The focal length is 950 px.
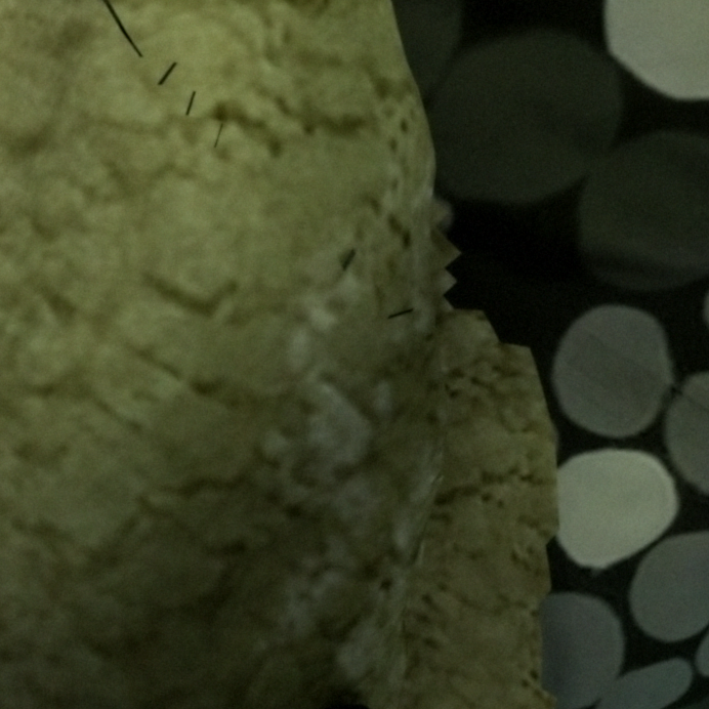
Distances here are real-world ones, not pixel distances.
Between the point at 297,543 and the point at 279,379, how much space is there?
0.02 m

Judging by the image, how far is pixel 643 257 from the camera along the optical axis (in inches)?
11.39

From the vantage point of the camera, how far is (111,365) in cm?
9.5

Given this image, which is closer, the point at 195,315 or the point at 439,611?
the point at 195,315

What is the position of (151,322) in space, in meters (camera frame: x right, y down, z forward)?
(-0.021, -0.003, 0.094)

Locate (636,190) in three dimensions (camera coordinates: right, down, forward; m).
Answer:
(0.083, -0.049, 0.288)

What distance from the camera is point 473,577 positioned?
16.8 centimetres

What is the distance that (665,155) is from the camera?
0.28 meters

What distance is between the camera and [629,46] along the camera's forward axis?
0.896 ft

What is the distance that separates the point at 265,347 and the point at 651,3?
0.712ft

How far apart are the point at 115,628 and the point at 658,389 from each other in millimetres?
243

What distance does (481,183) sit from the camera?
28.7 cm

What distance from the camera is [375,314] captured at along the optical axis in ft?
0.34

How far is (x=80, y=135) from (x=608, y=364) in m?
0.23

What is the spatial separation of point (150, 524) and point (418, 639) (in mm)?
83

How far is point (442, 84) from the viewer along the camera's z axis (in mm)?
280

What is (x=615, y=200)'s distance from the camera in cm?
28.8

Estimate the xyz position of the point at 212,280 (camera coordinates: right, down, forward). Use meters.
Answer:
(-0.014, -0.007, 0.094)

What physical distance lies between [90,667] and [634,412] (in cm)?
23.6
